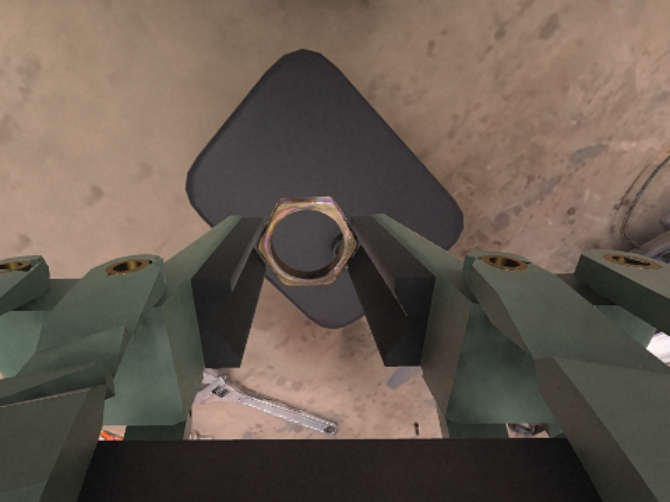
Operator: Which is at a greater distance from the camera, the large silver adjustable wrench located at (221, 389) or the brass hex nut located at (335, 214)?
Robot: large silver adjustable wrench
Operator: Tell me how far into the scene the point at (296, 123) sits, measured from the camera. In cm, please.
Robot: 20.8
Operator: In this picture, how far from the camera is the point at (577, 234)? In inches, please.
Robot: 21.0
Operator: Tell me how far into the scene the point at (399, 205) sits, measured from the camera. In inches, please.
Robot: 9.5
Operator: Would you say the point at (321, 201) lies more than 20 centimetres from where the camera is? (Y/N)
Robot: N
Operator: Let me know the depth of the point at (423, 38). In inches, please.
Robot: 15.6
